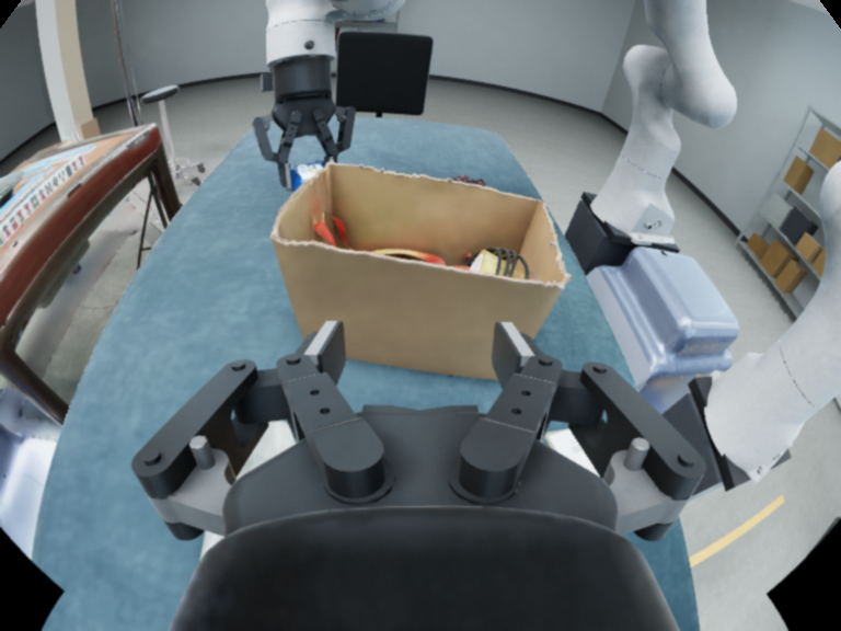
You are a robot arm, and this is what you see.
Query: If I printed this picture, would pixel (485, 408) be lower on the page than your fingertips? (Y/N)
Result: Y.
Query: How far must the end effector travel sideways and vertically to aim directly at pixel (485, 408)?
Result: Right 69 millimetres; down 144 millimetres.
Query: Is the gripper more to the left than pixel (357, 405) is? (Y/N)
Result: N.
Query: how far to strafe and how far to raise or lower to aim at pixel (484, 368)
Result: Right 68 millimetres; down 108 millimetres.
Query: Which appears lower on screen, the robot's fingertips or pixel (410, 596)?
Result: Pixel (410, 596).
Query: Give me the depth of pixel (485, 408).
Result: About 349 millimetres.
